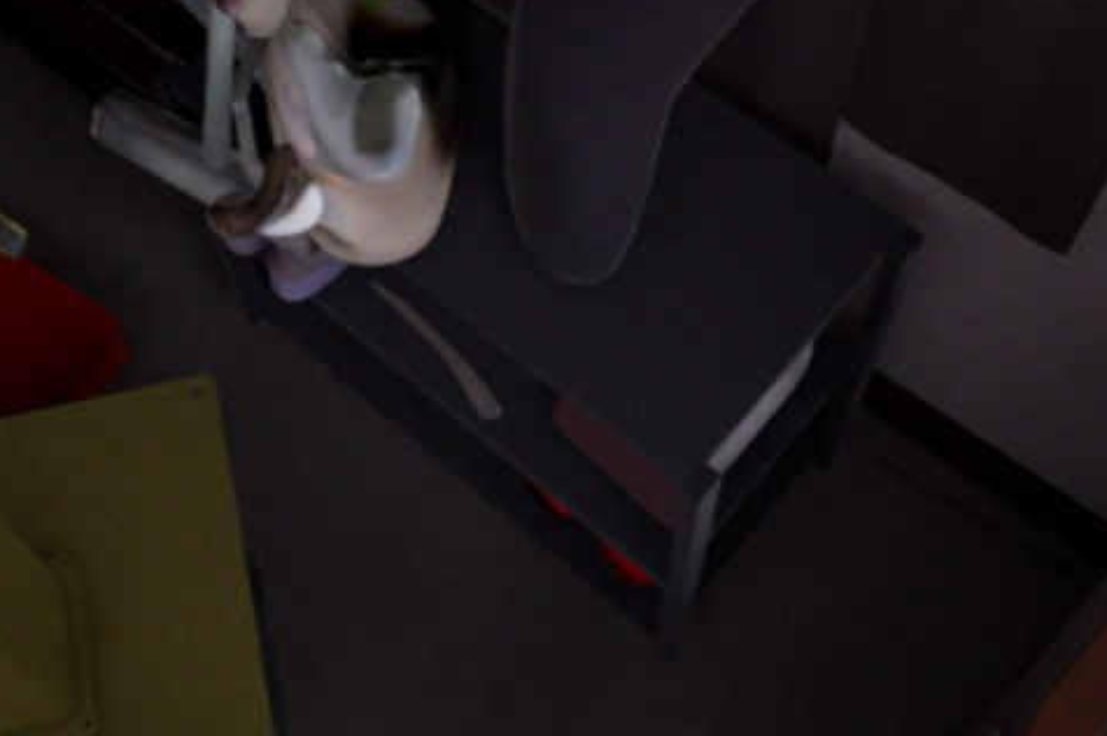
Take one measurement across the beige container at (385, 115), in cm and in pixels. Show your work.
True size ≈ 20.9 cm
Edges: (230, 98), (458, 143)
Size in pixels = √((458 - 230)² + (143 - 98)²) = 232 px
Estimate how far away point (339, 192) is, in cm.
150.9
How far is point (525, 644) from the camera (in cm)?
202.8
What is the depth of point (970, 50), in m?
1.429
